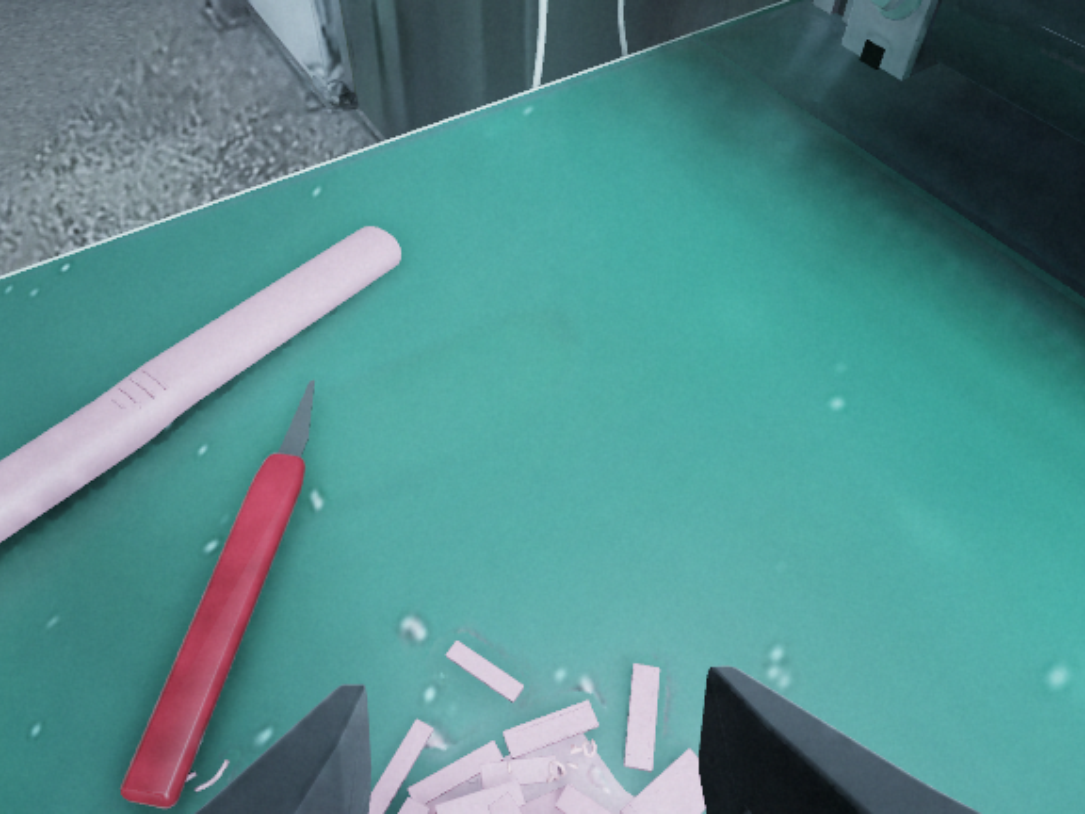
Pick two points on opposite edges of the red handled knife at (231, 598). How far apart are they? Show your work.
Physical size ≈ 13.8 cm
Edge pixels: (144, 804), (310, 416)
Size in the image = sqrt((310 - 144)^2 + (804 - 416)^2) = 422 px
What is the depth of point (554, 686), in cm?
25.6
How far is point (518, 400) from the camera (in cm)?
32.6
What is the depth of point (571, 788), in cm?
23.2
